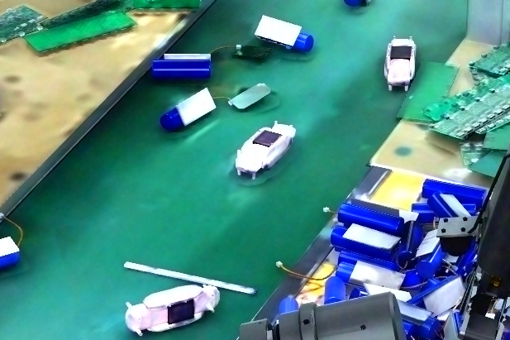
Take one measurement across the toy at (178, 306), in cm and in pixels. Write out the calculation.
Real size ≈ 9.7 cm
Edge pixels: (125, 321), (219, 295)
Size in pixels = √((219 - 125)² + (321 - 295)²) = 98 px
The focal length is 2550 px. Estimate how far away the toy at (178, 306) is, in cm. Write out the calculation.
Distance from the camera = focal length × real size / size in pixels = 2550 × 9.7 / 98 = 252.4 cm
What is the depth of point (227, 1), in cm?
296.1
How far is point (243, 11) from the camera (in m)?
2.938
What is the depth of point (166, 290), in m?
2.422
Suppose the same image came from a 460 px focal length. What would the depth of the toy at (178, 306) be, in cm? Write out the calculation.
Distance from the camera = focal length × real size / size in pixels = 460 × 9.7 / 98 = 45.5 cm
